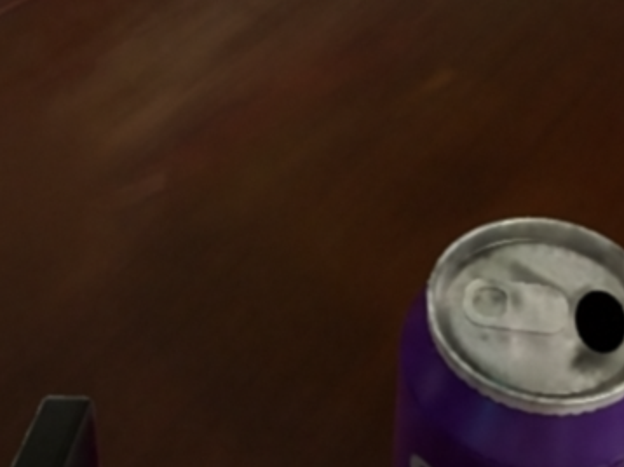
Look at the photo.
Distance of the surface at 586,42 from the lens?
about 20.6 in
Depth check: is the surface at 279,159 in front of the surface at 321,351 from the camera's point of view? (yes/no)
no
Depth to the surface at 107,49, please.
about 20.6 in
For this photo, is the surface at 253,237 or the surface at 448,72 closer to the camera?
the surface at 253,237
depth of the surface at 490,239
about 10.6 in
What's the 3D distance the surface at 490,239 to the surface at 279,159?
about 8.3 in
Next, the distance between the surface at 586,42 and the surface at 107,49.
about 9.3 in
